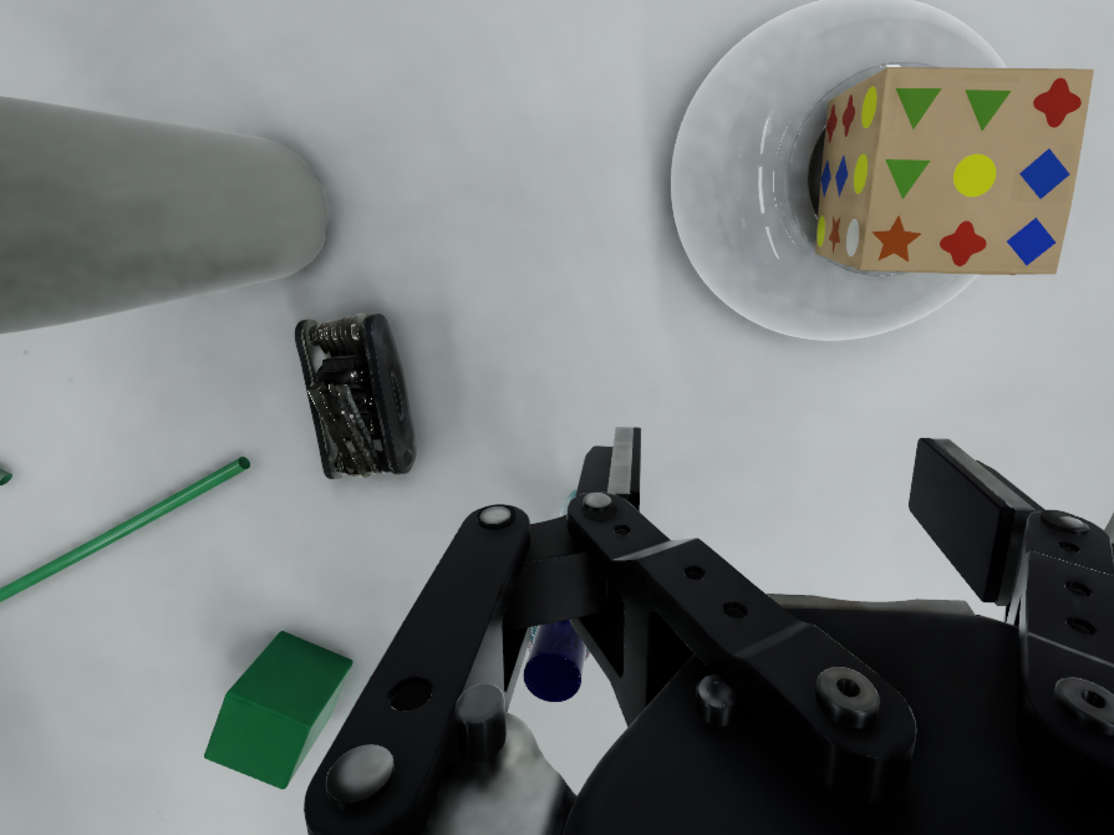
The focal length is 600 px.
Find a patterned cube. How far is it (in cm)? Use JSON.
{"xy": [1012, 187], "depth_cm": 16.0}
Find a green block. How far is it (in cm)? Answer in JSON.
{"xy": [268, 723], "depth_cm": 32.4}
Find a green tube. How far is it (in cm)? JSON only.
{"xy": [131, 524], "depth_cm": 34.9}
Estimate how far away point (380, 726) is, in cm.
6.8
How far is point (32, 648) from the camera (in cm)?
38.3
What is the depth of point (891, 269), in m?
0.168
